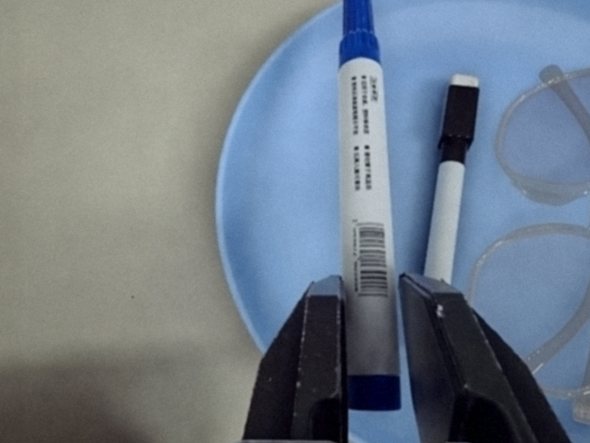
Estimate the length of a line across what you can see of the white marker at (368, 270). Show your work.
Physical size: about 9.4 cm
Opposite edges: (357, 59), (376, 411)
Size in the image = sqrt((376 - 357)^2 + (411 - 59)^2) = 353 px
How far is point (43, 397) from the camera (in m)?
0.156
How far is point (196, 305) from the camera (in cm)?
16.3
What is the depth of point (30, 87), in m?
0.200
